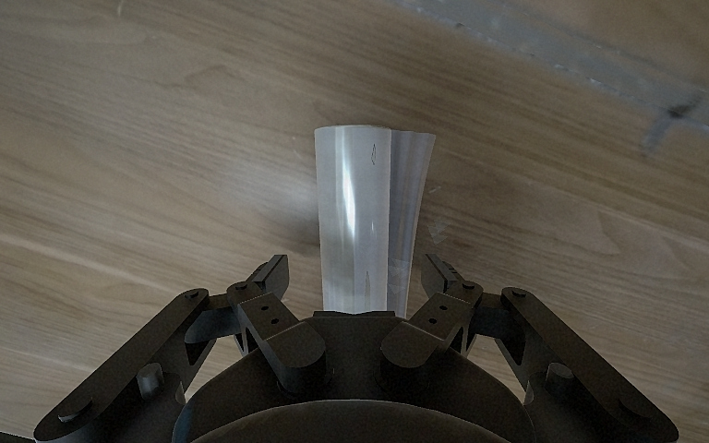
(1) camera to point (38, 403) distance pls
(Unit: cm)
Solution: 22.3 centimeters
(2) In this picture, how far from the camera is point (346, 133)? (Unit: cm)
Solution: 11.7 centimeters
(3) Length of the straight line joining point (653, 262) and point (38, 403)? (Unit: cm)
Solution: 54.9 centimeters
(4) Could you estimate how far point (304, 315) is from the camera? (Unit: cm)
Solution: 19.6 centimeters
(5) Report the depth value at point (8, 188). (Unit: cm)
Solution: 17.0 centimeters
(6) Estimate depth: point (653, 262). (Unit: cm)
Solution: 18.2 centimeters
